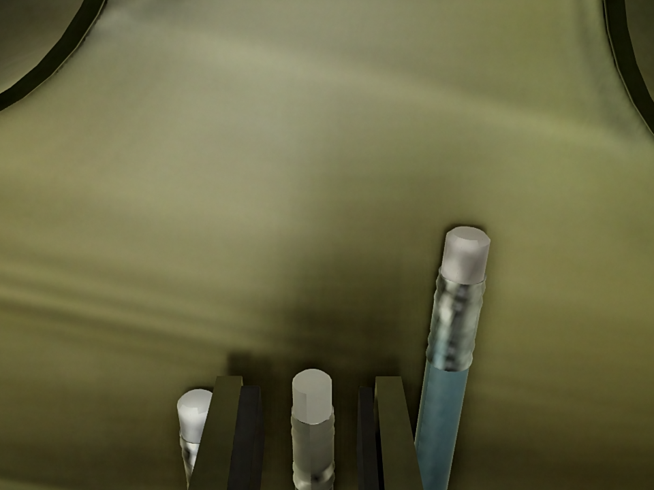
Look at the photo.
[INFO] the blue pencil at (461,332) z distance from camera: 10 cm
[INFO] pixel (418,469) depth estimate: 9 cm
[INFO] range the blue pencil at (461,332) to pixel (257,418): 3 cm
[INFO] depth of pixel (616,54): 9 cm
[INFO] camera depth of pixel (455,278): 10 cm
[INFO] estimated 3D distance, pixel (328,382) to pixel (455,278): 3 cm
[INFO] Euclidean pixel (402,437)–pixel (616,54): 6 cm
[INFO] line length pixel (448,418) to pixel (418,469): 2 cm
